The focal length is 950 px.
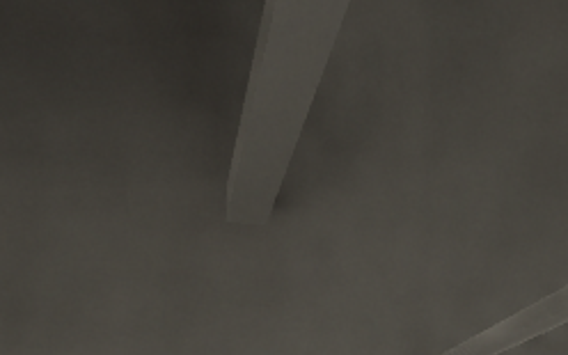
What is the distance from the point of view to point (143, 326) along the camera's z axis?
34.80 inches

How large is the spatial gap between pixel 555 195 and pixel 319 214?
24.9 centimetres

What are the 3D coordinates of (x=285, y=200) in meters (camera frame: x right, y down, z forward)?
(0.001, 0.023, 0.943)

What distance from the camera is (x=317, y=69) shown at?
1.994 feet

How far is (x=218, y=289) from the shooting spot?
35.62 inches

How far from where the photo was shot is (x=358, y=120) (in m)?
0.983

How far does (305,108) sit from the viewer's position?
0.666 m

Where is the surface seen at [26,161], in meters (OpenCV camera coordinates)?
(-0.252, -0.016, 0.923)

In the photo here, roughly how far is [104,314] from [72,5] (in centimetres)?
32.7

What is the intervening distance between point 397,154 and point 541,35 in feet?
0.728

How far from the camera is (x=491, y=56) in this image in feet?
3.372

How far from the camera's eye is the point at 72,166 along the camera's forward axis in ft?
3.043

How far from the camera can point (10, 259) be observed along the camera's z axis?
2.917 ft

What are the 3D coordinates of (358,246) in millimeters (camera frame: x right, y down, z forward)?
(74, 68, 937)

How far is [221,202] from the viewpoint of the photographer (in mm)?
934

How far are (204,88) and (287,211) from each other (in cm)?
15.5
